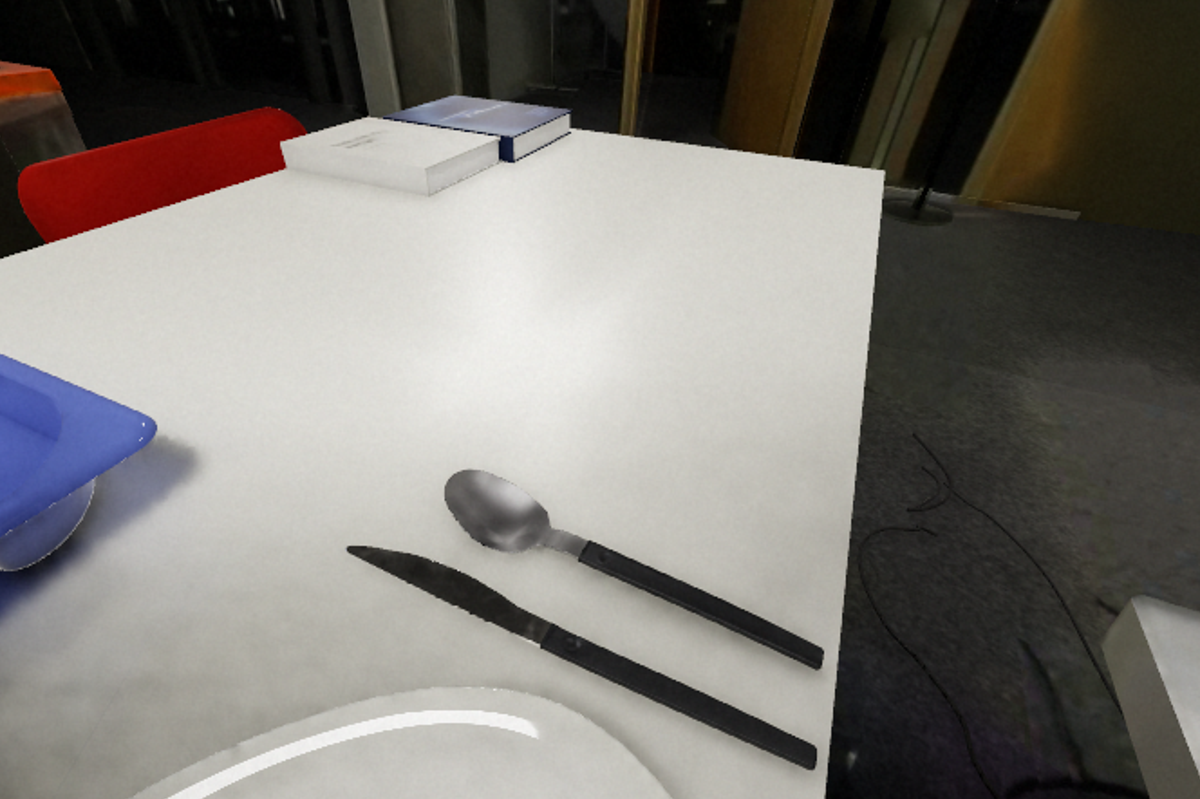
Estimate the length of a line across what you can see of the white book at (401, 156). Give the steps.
True size ~ 26.4 cm
Opposite edges: (287, 139), (484, 169)
Apparent size = sqrt((484 - 287)**2 + (169 - 139)**2) = 199 px
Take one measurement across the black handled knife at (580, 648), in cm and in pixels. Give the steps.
True size ~ 20.9 cm
Opposite edges: (370, 545), (816, 765)
Apparent size = sqrt((816 - 370)**2 + (765 - 545)**2) = 497 px
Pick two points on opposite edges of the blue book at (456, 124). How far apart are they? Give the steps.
True size ~ 28.2 cm
Opposite edges: (383, 116), (562, 138)
Apparent size = sqrt((562 - 383)**2 + (138 - 116)**2) = 180 px
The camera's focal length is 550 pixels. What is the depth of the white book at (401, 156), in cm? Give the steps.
Distance = focal length * true size / apparent size = 550 * 26.4 / 199 = 73.0 cm
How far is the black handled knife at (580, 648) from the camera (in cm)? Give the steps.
Distance = focal length * true size / apparent size = 550 * 20.9 / 497 = 23.1 cm
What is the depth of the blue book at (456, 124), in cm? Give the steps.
Distance = focal length * true size / apparent size = 550 * 28.2 / 180 = 86.2 cm
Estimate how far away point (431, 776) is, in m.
0.172
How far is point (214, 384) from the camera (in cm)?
37.2
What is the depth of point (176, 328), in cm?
42.6
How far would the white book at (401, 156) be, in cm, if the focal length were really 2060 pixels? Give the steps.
Distance = focal length * true size / apparent size = 2060 * 26.4 / 199 = 273.3 cm
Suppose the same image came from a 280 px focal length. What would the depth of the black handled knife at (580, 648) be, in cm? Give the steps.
Distance = focal length * true size / apparent size = 280 * 20.9 / 497 = 11.8 cm
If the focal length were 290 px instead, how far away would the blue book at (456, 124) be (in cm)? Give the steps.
Distance = focal length * true size / apparent size = 290 * 28.2 / 180 = 45.4 cm
